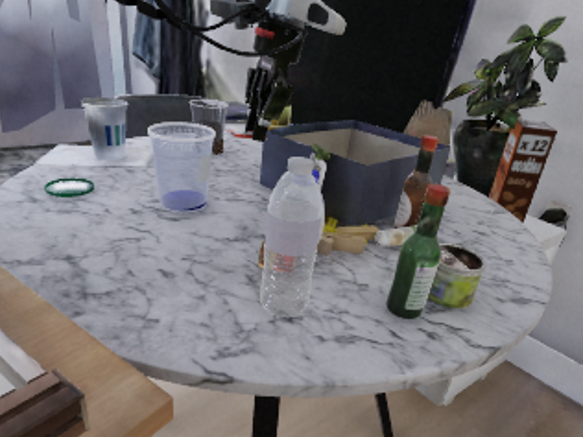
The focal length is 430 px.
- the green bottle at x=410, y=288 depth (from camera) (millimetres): 534
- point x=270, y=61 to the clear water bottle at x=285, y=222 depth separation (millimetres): 209
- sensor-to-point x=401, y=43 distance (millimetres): 1499
